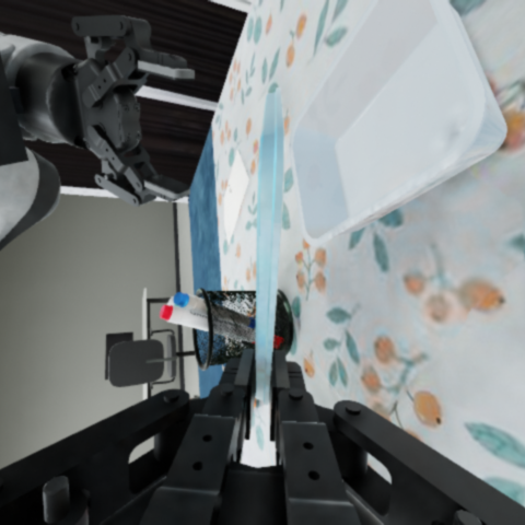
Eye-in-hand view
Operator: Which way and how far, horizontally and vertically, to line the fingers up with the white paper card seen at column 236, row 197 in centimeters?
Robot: left 5.8; up 11.5
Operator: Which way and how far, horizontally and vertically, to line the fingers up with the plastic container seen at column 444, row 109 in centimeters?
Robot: right 10.2; up 13.6
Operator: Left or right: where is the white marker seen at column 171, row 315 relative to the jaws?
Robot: left
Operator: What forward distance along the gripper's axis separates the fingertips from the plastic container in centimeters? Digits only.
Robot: 5.6
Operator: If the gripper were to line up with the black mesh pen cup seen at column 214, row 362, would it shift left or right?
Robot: left
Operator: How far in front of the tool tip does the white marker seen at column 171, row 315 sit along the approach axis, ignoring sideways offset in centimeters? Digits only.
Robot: 14.0
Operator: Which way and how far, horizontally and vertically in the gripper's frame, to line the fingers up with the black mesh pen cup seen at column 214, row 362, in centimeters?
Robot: left 5.6; down 7.5
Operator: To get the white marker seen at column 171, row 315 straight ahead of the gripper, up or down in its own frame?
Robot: down
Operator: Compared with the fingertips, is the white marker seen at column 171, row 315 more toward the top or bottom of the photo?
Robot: top
